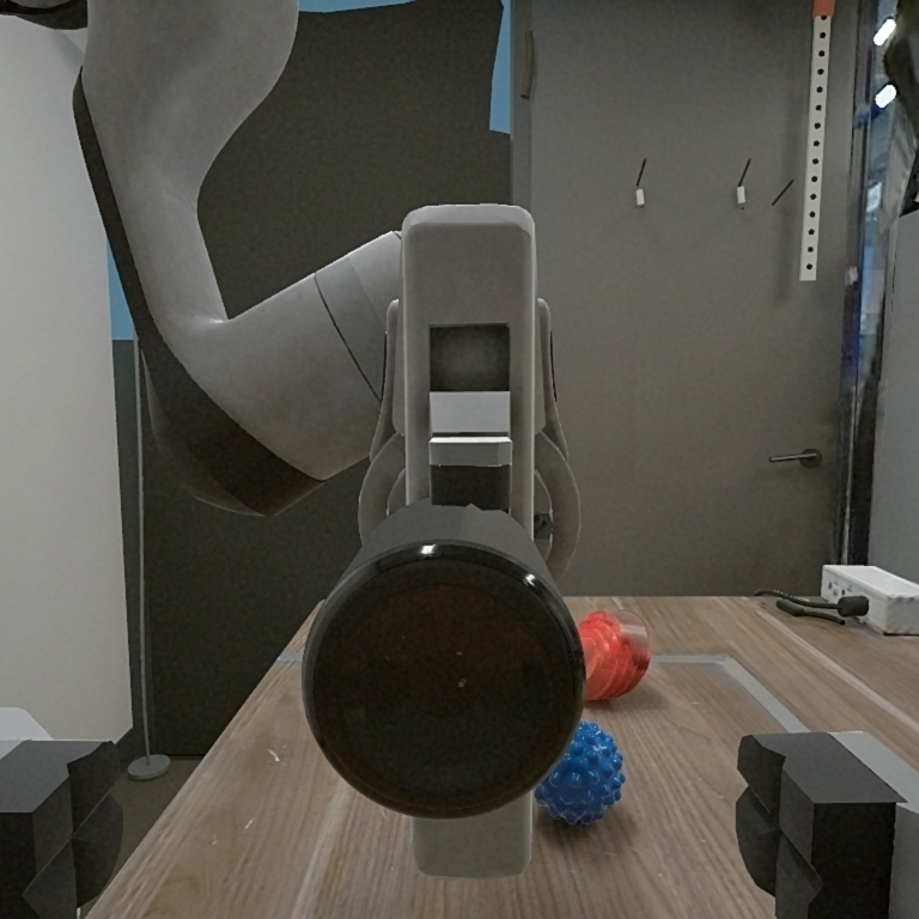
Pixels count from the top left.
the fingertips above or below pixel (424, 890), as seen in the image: above
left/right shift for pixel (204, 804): 0.16 m left
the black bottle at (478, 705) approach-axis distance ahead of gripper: 0.02 m
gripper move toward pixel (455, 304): 0.00 m right, 0.07 m up, 0.10 m forward
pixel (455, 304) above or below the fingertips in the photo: above
